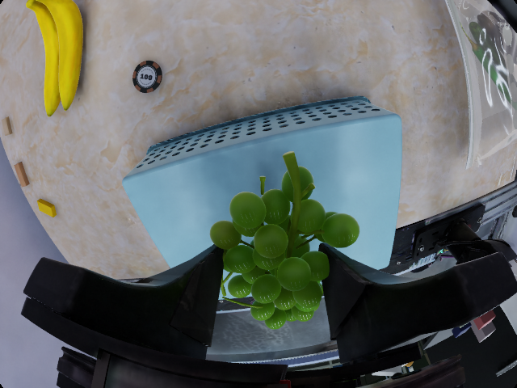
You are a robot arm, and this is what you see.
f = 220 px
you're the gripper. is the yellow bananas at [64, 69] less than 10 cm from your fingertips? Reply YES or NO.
NO.

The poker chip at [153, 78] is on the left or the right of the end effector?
Left.

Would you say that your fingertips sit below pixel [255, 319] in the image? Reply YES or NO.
NO.

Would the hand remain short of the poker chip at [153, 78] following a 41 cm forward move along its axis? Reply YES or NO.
NO.

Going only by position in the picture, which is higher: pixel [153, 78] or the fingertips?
Pixel [153, 78].

